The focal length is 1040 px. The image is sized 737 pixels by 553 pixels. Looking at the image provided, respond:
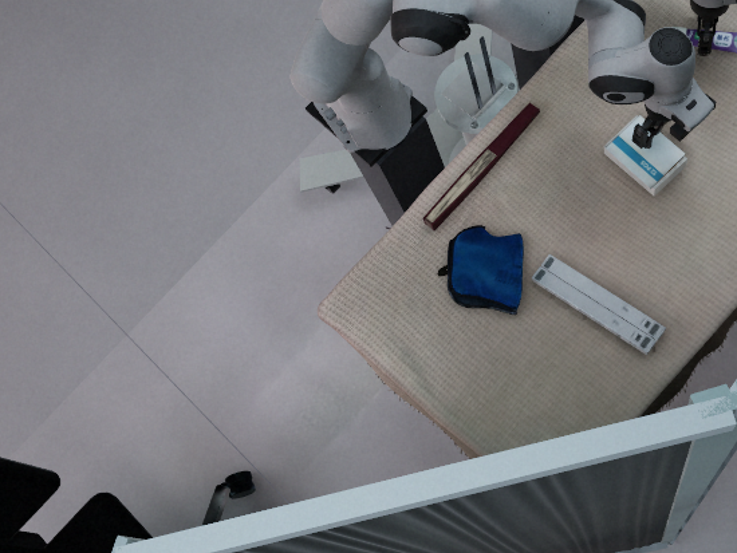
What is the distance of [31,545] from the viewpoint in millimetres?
2276

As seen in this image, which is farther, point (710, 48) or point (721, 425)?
point (710, 48)

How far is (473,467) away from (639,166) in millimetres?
1263

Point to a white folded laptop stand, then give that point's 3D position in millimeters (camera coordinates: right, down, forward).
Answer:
(637, 326), at (501, 93, 1913)

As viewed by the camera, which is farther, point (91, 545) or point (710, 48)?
point (91, 545)

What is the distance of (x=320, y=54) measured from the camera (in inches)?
71.21

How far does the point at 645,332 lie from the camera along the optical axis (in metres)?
1.91

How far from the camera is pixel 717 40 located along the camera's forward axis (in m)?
2.05

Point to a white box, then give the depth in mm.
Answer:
[619,151], 2008 mm

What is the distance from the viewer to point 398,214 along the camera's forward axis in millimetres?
2509

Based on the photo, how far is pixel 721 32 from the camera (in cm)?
206.1

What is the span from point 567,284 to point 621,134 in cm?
32.0

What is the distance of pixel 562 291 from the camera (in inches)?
77.44

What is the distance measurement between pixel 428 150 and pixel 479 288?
0.41 metres

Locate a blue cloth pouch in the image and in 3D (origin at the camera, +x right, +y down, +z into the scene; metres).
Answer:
(495, 268), at (0.247, -0.016, 2.011)

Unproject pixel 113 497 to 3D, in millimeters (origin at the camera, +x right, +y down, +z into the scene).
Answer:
(-566, 491, 2334)

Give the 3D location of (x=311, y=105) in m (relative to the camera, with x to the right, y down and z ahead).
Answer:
(-0.121, -0.366, 2.223)

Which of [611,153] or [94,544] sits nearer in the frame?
[611,153]

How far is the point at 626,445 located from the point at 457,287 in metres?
1.18

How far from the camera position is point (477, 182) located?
208.6 cm
